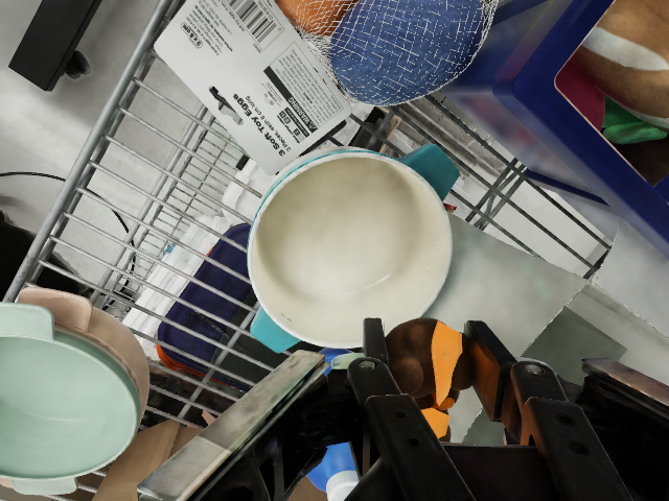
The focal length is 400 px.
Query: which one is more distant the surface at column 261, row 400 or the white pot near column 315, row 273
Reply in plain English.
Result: The white pot near column 315, row 273 is deeper.
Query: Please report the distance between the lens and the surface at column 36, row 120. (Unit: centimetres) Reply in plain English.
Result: Somewhere near 87.8 centimeters.
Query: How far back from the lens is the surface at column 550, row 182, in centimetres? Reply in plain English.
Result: The camera is 26.1 centimeters from the surface at column 550, row 182.
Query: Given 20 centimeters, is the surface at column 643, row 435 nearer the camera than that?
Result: Yes.
